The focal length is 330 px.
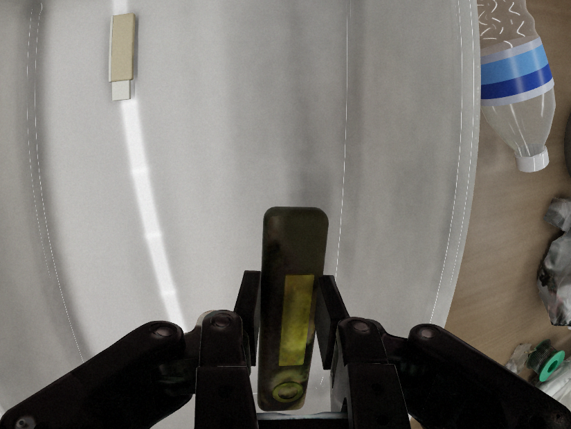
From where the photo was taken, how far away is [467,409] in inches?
2.63

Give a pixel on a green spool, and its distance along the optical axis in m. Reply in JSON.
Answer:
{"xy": [541, 360], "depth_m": 0.289}

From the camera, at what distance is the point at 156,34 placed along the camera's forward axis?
0.168m

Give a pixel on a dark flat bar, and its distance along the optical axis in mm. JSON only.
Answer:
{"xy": [305, 233], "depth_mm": 123}

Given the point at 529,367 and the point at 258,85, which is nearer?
the point at 258,85

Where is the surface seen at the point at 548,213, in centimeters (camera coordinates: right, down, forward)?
(25.5, -0.1, 24.5)

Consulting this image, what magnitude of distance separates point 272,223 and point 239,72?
11.0cm

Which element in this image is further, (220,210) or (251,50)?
(220,210)

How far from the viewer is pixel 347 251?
0.219 m

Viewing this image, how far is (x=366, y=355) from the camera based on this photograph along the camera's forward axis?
7.7cm

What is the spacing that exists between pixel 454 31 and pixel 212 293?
20.9cm

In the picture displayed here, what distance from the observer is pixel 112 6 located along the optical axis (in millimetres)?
157

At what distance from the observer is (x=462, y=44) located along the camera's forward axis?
0.331 ft

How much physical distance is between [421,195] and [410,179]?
0.011 metres

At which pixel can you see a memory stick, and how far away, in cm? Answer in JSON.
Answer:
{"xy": [119, 85], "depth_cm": 16.8}

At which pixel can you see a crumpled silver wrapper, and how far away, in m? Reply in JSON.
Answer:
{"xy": [568, 256], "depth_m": 0.227}

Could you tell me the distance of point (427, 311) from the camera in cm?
13.3

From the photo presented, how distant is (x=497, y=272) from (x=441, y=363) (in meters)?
0.239

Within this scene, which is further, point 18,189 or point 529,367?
point 529,367

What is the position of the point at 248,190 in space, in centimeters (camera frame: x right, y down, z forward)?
(-2.3, -1.5, 20.3)

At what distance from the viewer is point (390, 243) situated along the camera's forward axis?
16.6 cm
